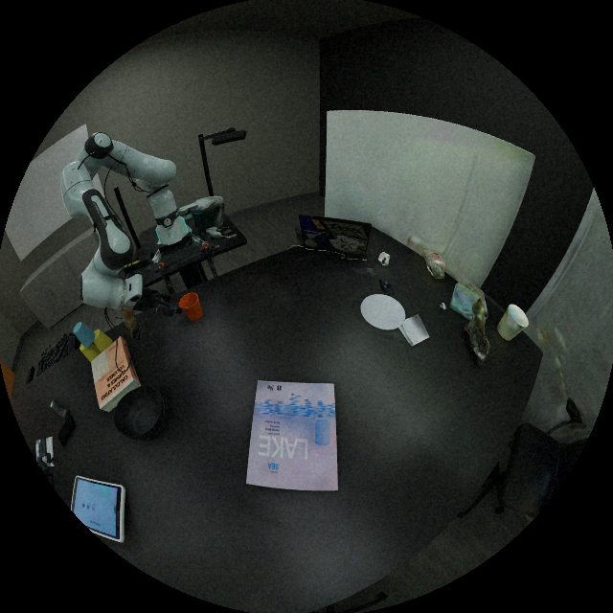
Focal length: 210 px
Camera-to-black bowl seen at 148,415 range, in inches?
=> 18
dist the spot at pixel 383,336 to the spot at pixel 220,258, in inches?
=> 84
I want the one farther from the camera, the laptop seen at 358,241 or the light purple book seen at 300,438.
=> laptop
Okay, the orange cup seen at 192,312 versus the spot at pixel 220,258: which one's closer to the camera?
=> orange cup seen at 192,312
How far away does the tub seen at 510,329 sit from the point where this was shot, in inches?
=> 23
